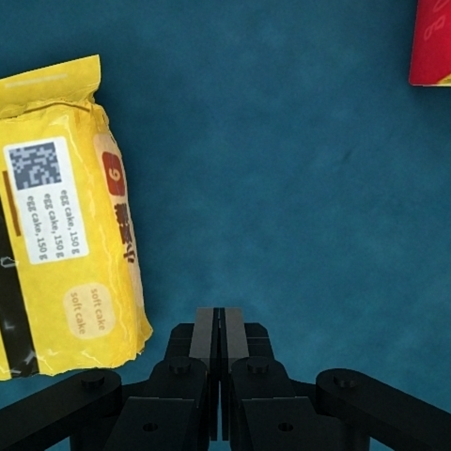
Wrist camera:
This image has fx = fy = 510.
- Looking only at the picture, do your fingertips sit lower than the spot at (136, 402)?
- No.
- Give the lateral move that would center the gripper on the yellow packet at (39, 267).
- Left 3.3 in.
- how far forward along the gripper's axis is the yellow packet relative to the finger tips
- 3.2 in.
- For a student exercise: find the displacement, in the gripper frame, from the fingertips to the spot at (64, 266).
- Left 2.8 in, up 0.0 in, forward 3.2 in.
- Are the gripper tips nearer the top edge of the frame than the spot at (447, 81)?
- No.
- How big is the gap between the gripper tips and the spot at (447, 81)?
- 6.3 in.
